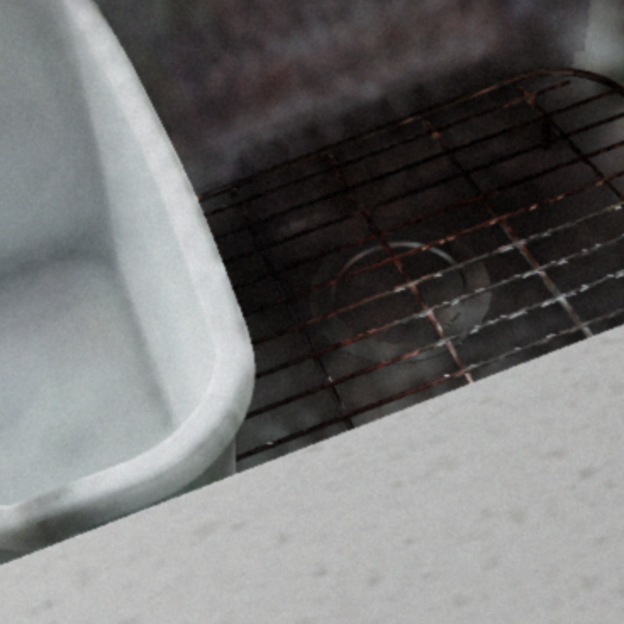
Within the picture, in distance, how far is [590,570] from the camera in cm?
24.6

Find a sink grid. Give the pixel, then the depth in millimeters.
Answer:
(604, 180), 641 millimeters

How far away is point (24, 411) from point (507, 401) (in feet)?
1.214

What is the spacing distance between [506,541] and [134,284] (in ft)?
1.215

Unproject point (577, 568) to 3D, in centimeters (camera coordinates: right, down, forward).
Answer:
(6.2, 6.0, 24.6)

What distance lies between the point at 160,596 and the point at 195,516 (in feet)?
0.076

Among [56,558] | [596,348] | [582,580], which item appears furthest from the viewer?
[596,348]

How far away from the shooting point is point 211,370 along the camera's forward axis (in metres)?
0.405

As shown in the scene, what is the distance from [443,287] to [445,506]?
393mm

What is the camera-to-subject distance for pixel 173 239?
43.3 centimetres

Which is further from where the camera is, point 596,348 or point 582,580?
point 596,348

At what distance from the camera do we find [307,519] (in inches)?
10.36

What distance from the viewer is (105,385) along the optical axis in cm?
58.2

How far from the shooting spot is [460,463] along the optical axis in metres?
0.268

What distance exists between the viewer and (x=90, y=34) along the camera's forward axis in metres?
0.479

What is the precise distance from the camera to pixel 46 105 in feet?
1.939

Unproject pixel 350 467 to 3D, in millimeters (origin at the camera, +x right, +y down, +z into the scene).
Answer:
(10, 41, 272)

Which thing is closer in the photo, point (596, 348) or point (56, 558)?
point (56, 558)
